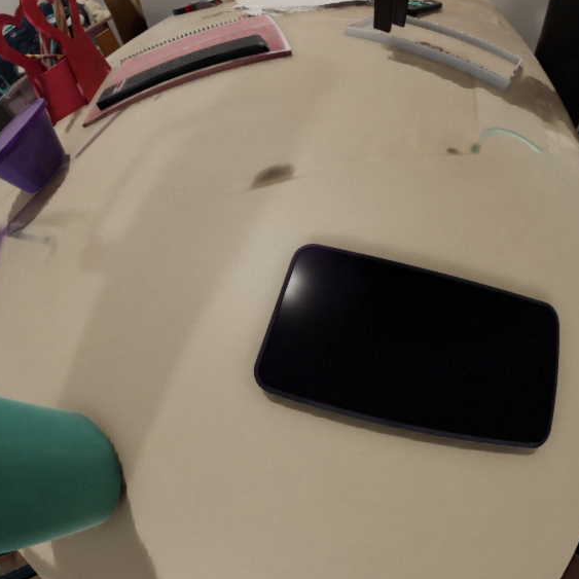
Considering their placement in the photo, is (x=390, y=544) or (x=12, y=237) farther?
(x=12, y=237)

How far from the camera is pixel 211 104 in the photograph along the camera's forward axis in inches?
9.65

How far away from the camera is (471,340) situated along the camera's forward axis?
0.400ft

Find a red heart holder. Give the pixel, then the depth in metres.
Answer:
[88,74], 0.316 metres

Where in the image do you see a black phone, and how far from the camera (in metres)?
(374, 306), 0.136 metres

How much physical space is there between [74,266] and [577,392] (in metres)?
0.354

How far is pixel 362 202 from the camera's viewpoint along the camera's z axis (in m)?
0.172

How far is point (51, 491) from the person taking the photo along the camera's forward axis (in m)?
0.074

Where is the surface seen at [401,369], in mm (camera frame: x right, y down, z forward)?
(50, 36, 122)

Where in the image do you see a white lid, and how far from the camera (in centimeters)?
(366, 32), 27.1 centimeters

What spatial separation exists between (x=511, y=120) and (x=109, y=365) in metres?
0.384

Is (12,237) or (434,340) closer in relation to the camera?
(434,340)

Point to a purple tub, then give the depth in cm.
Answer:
(16,164), 19.7 cm

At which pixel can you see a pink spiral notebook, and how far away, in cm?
(178, 48), 33.2 cm

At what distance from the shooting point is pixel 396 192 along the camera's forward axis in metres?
0.172

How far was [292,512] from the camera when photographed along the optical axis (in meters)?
0.111

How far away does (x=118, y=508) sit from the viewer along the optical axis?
0.381 ft

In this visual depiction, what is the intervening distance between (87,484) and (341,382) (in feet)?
0.436

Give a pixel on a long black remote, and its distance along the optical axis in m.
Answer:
(194, 62), 0.262 m

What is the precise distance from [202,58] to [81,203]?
218 mm

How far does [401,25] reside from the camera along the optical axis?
0.816 feet

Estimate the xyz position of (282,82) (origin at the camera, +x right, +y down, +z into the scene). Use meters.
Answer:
(-0.006, -0.206, 0.245)

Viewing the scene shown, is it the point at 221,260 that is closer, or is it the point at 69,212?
the point at 221,260
